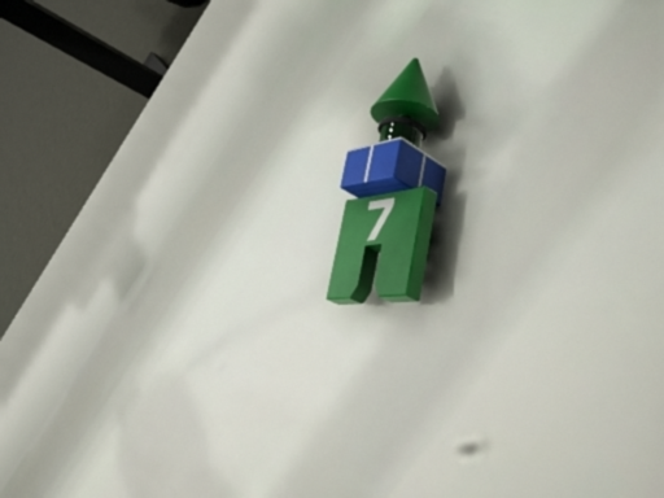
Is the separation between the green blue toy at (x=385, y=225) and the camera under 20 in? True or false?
True.

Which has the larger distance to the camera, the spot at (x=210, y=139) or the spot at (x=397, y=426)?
The spot at (x=210, y=139).

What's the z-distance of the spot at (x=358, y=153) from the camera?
~9 in.

